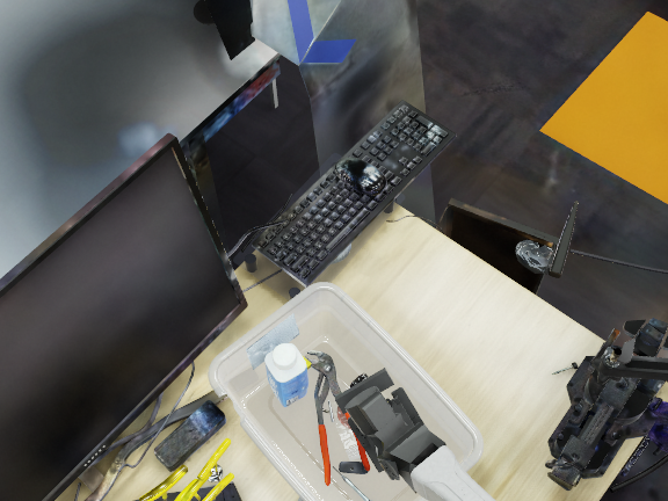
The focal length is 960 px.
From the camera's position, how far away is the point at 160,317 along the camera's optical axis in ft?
4.973

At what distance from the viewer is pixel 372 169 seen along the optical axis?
1.790m

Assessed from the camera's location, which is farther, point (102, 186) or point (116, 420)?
point (102, 186)

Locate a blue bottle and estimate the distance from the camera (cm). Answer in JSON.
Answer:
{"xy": [283, 384], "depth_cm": 156.9}

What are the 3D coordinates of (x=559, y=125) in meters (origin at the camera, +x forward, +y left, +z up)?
(2.946, -0.686, 0.379)

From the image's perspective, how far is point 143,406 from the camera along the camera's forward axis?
1581 millimetres

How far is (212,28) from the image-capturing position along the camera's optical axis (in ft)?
6.960

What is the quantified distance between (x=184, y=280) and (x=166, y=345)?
0.392 feet

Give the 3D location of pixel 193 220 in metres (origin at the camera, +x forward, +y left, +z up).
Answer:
(1.470, 0.216, 0.045)

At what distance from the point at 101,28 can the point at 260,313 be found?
80.9 centimetres

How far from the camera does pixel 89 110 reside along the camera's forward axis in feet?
6.598

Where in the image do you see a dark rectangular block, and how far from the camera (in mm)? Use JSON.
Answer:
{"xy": [201, 427], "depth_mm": 1618}

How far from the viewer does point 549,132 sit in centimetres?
293.4

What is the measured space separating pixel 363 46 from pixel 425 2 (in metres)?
1.212

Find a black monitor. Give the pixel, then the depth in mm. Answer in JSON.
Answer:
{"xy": [142, 307], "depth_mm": 1471}

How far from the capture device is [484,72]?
120.47 inches

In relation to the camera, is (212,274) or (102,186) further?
(102,186)

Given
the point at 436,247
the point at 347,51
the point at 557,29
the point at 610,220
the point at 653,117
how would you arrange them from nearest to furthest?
the point at 436,247
the point at 347,51
the point at 610,220
the point at 653,117
the point at 557,29

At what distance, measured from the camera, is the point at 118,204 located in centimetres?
133.2

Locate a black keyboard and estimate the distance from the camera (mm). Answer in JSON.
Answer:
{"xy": [331, 201], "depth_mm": 1803}

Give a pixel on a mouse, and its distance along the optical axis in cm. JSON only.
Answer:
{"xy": [374, 180], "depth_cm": 177.8}

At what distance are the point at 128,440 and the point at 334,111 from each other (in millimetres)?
870

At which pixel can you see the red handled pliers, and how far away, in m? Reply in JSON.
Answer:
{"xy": [331, 379], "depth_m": 1.669}
